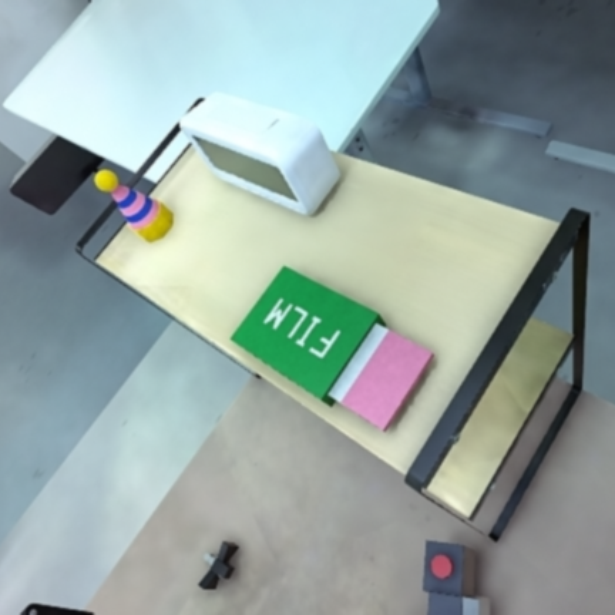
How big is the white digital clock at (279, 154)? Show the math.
Real size ≈ 14.0 cm
Opposite edges: (185, 114), (337, 180)
Size in the image = √((337 − 185)² + (180 − 114)²) = 166 px
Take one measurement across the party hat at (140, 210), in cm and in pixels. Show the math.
Real size ≈ 7.8 cm
Opposite edges: (101, 170), (164, 234)
Size in the image = √((164 − 101)² + (234 − 170)²) = 90 px
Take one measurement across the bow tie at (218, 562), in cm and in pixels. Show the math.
Real size ≈ 6.1 cm
Opposite edges: (213, 589), (223, 541)
Size in the image = √((223 − 213)² + (589 − 541)²) = 49 px
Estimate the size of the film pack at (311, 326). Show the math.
Real size ≈ 6.9 cm
Opposite edges: (280, 373), (335, 292)
Size in the image = √((335 − 280)² + (373 − 292)²) = 98 px
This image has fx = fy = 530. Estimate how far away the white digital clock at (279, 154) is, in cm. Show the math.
Distance from the camera = focal length × real size / size in the image = 530 × 14.0 / 166 = 44.7 cm
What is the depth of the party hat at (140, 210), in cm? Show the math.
Distance from the camera = focal length × real size / size in the image = 530 × 7.8 / 90 = 45.9 cm
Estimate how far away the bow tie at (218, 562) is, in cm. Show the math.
Distance from the camera = focal length × real size / size in the image = 530 × 6.1 / 49 = 66.0 cm
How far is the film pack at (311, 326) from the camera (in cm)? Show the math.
Distance from the camera = focal length × real size / size in the image = 530 × 6.9 / 98 = 37.3 cm
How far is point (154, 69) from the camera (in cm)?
136.7
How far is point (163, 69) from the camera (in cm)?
135.2
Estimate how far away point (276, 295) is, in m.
0.392
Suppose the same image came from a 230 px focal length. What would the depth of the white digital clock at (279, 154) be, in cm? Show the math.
Distance from the camera = focal length × real size / size in the image = 230 × 14.0 / 166 = 19.4 cm
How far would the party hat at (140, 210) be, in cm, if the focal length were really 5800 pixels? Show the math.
Distance from the camera = focal length × real size / size in the image = 5800 × 7.8 / 90 = 502.7 cm
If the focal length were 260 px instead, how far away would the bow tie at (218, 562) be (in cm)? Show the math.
Distance from the camera = focal length × real size / size in the image = 260 × 6.1 / 49 = 32.4 cm
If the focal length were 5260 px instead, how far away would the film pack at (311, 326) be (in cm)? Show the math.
Distance from the camera = focal length × real size / size in the image = 5260 × 6.9 / 98 = 370.3 cm
